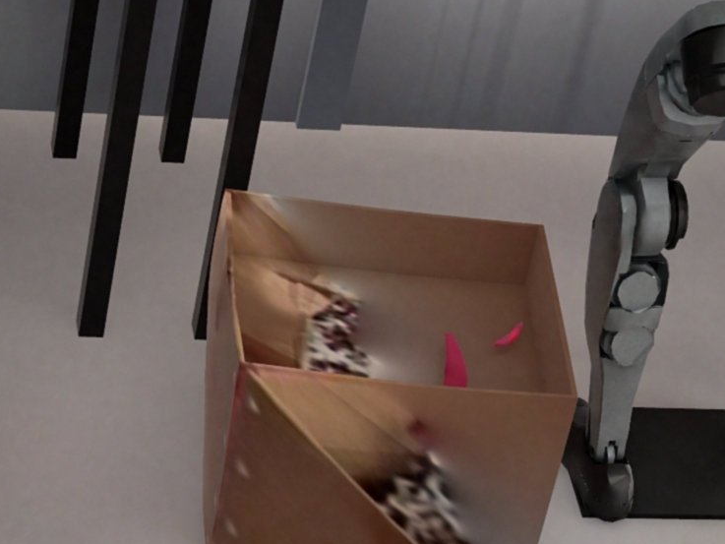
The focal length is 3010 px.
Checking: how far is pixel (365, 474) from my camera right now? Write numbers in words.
eleven feet
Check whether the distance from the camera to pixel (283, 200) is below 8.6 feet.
nope
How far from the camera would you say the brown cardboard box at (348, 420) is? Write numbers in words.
eleven feet
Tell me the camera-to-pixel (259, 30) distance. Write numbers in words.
eleven feet
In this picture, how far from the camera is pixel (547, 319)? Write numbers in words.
eleven feet
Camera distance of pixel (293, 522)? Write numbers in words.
eleven feet
